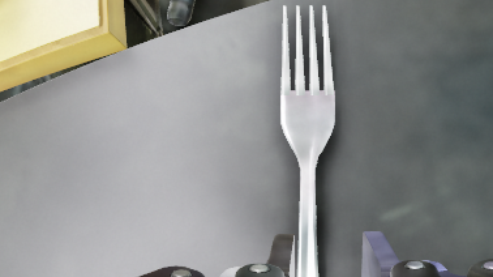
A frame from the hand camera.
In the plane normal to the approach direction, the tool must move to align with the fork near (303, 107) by 10 mm to the left and 54 mm up.
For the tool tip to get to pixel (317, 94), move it 4 mm to the left, 60 mm up and 33 mm forward.
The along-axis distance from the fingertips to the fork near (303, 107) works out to 32 mm.
